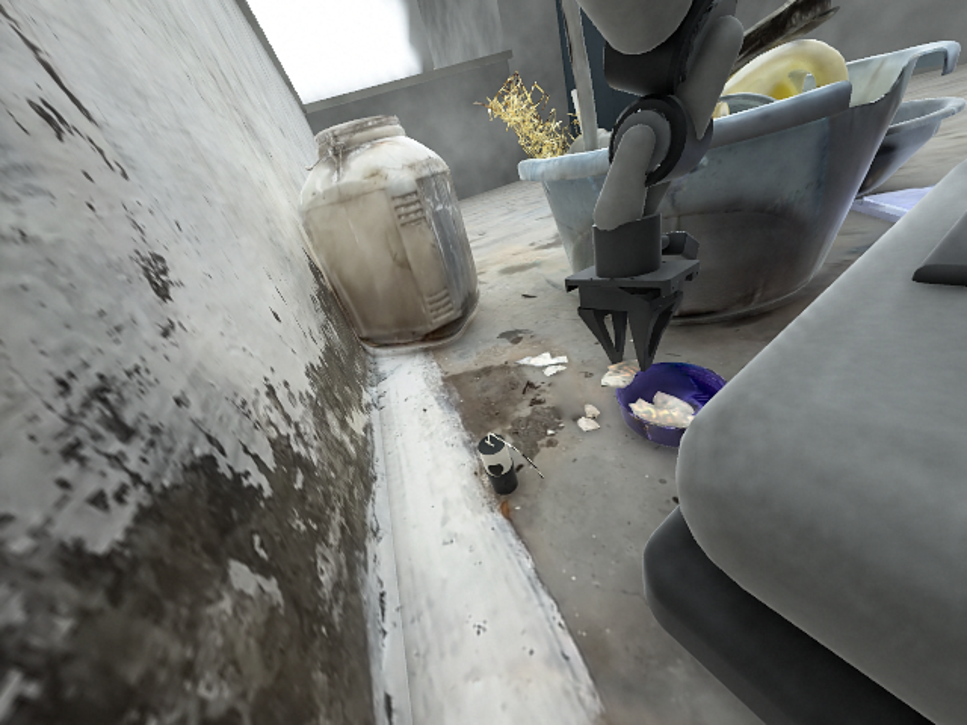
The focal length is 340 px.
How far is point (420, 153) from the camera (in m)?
0.57
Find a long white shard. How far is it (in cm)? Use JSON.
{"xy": [614, 376], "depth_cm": 32.2}
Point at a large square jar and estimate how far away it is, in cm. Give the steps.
Location: (370, 254)
Opposite edges: (316, 255), (460, 213)
Size in pixels = √((460 − 316)² + (255 − 213)²) = 150 px
True size ≈ 27.4 cm
Depth = focal length × true size / size in pixels = 340 × 27.4 / 150 = 62.1 cm
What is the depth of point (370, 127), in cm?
53.3
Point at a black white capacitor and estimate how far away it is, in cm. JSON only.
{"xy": [488, 452], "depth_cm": 32.1}
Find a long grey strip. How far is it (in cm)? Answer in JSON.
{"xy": [573, 8], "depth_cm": 35.1}
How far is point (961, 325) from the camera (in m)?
0.12
